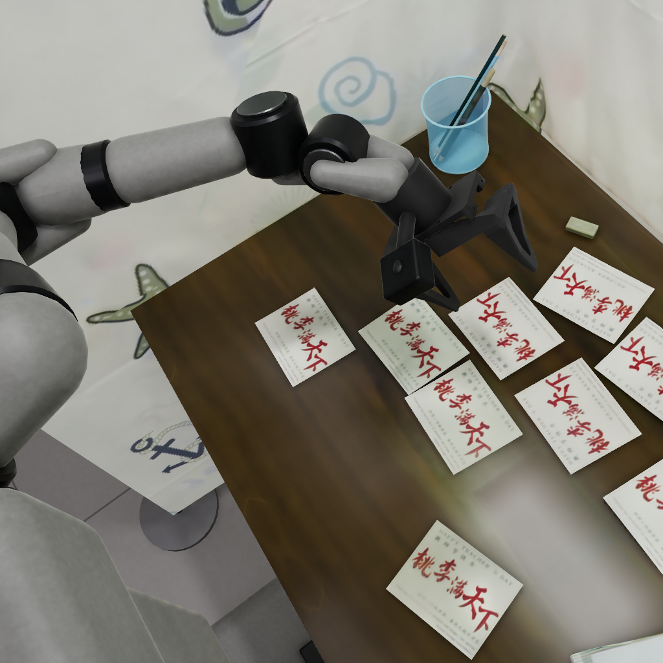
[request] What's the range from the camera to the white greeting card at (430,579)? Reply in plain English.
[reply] Approximately 77.3 cm.
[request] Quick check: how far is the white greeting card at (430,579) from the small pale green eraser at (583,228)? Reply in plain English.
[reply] My estimate is 46.6 cm.
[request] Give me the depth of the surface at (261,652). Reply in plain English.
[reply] Maybe 129.4 cm.
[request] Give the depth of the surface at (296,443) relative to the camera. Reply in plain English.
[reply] I'd say 87.4 cm.
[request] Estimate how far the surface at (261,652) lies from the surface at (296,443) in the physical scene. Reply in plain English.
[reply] Somewhere around 60.6 cm.
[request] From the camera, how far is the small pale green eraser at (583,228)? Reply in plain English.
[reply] Somewhere near 92.4 cm.
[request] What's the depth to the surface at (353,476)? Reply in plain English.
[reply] 84.2 cm, roughly.
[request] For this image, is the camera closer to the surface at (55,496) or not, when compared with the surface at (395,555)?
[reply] nope
